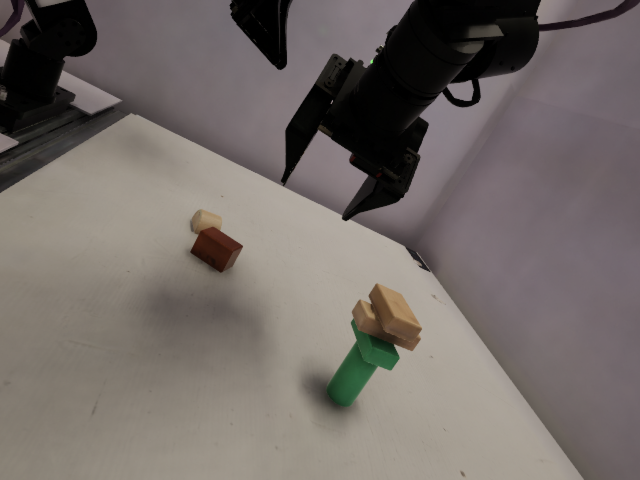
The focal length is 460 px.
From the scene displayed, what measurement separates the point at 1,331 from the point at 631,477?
0.645 meters

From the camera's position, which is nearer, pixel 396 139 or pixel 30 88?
pixel 396 139

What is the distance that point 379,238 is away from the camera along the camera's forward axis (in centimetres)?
108.2

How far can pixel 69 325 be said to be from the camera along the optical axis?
35.5 cm

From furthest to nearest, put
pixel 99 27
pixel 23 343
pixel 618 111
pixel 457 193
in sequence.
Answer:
pixel 457 193 > pixel 99 27 > pixel 618 111 > pixel 23 343

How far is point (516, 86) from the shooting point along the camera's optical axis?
1.057m

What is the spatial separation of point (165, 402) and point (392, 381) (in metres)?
0.274

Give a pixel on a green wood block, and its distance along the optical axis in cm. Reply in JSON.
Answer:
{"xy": [382, 351], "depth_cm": 39.6}

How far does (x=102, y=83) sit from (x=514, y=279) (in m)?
0.894

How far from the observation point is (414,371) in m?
0.574

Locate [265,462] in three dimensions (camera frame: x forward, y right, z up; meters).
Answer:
(0.332, -0.039, -0.159)

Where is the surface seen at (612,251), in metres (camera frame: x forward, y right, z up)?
(0.662, 0.435, -0.017)

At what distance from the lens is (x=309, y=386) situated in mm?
437

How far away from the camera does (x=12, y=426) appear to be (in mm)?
267

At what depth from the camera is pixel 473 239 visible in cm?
98.2

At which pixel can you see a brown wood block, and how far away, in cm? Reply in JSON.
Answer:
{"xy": [221, 257], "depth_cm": 53.8}

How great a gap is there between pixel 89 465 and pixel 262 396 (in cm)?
14.8

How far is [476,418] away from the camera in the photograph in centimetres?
54.8

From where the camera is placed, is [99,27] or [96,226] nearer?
[96,226]
